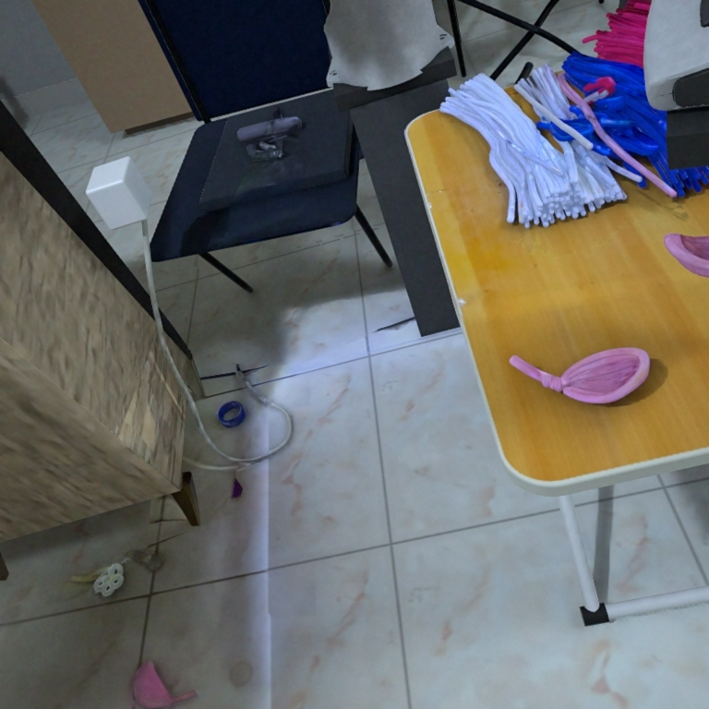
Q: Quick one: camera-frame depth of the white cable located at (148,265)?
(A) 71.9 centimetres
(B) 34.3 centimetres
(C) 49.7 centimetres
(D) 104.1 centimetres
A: (D) 104.1 centimetres
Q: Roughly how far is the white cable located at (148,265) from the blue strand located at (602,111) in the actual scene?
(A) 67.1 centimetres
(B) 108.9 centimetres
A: (A) 67.1 centimetres
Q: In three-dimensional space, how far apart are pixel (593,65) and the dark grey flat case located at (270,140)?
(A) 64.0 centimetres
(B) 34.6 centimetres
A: (A) 64.0 centimetres
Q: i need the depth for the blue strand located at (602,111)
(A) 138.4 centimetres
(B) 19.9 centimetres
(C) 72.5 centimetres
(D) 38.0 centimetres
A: (C) 72.5 centimetres
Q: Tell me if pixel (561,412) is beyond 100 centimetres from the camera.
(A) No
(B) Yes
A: (A) No
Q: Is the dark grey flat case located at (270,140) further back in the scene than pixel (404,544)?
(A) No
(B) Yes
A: (B) Yes
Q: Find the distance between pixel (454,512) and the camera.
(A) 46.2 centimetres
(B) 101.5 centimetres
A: (B) 101.5 centimetres
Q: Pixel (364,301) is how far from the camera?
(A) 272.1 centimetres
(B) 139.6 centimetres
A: (B) 139.6 centimetres
